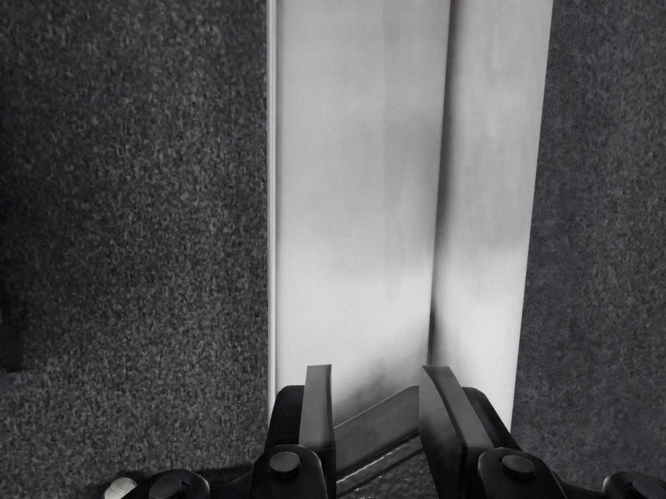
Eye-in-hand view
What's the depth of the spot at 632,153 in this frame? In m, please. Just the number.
1.131
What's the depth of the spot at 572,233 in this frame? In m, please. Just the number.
1.131
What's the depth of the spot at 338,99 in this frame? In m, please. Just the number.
0.168
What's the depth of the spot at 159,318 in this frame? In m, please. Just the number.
0.935
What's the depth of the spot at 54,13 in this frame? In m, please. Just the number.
0.802
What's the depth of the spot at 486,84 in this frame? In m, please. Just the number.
0.162
